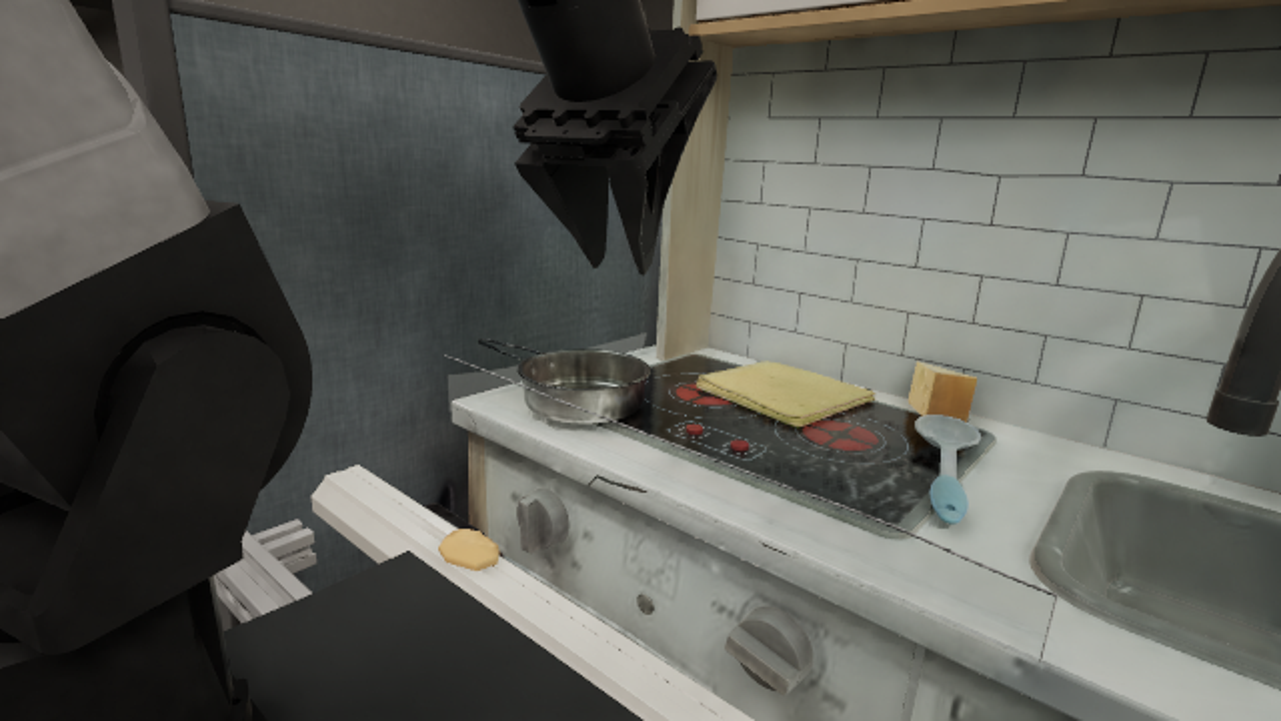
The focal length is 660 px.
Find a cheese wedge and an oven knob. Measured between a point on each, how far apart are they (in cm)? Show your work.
Cheese wedge: pixel (931, 393), depth ≈ 49.2 cm
Oven knob: pixel (543, 515), depth ≈ 45.0 cm
Gap in the image plane ≈ 29.3 cm
Depth gap = 49.2 - 45.0 = 4.2 cm
Straight-line distance = sqrt(gap in the image plane^2 + depth gap^2) = sqrt(29.3^2 + 4.2^2) = 29.6 cm
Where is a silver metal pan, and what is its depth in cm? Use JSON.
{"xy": [615, 389], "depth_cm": 45.8}
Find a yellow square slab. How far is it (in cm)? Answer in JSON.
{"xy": [781, 387], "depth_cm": 53.7}
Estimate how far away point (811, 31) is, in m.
0.510
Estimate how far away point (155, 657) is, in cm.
15.7
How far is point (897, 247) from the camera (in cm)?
54.1
